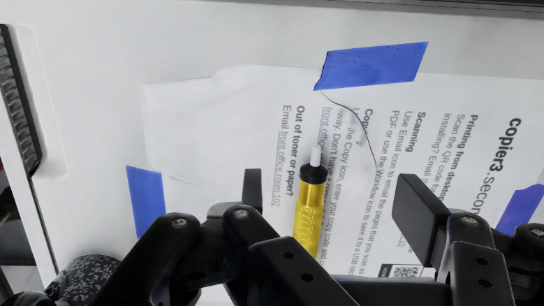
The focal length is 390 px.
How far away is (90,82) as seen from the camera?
230 mm

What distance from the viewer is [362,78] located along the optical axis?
0.783 feet

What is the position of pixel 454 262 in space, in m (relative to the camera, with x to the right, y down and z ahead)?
(0.045, 0.027, 0.097)

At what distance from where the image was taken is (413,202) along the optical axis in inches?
5.95

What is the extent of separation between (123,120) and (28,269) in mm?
1609

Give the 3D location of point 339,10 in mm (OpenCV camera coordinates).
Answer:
(37, -80, 218)

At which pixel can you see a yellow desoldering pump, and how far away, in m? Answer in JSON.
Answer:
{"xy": [313, 171], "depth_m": 0.253}

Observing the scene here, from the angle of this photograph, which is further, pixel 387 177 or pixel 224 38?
pixel 387 177

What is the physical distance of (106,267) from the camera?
0.288 metres

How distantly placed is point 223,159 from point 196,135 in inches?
1.00

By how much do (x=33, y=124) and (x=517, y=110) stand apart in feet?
1.068

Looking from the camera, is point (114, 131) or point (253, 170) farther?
point (114, 131)

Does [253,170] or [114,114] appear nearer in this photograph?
[253,170]

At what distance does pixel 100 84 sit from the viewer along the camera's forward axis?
231 millimetres

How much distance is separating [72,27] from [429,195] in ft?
0.666

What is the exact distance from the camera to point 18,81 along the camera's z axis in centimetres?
24.6

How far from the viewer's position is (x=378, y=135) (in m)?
0.261

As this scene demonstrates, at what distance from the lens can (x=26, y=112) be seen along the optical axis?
0.846 feet
